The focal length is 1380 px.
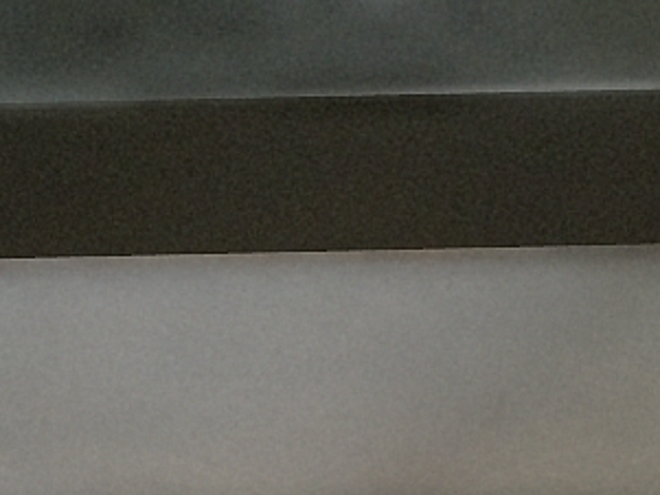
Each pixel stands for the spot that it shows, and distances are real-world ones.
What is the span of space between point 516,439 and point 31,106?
0.263 ft

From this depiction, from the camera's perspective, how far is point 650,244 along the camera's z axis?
0.444 ft

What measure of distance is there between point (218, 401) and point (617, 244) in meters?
0.05

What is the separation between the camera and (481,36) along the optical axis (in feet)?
0.40

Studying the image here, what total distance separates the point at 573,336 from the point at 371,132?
0.04 metres

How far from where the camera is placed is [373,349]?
0.15m

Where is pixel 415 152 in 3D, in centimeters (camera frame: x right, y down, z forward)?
(0.8, -0.9, 12.4)

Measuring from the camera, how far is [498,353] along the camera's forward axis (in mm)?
155

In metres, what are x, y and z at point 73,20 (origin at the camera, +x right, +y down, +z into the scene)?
(-0.023, -0.020, 0.124)

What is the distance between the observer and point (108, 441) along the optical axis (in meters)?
0.17

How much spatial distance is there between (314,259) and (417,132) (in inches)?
0.93

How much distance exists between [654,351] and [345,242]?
42 mm

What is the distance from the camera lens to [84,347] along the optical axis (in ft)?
0.50

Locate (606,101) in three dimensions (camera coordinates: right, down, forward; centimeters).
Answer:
(2.4, -1.3, 11.8)

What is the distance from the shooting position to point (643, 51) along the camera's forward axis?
0.12 metres

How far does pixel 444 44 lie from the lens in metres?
0.12

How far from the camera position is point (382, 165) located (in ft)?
0.41

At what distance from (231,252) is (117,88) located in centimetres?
2.4
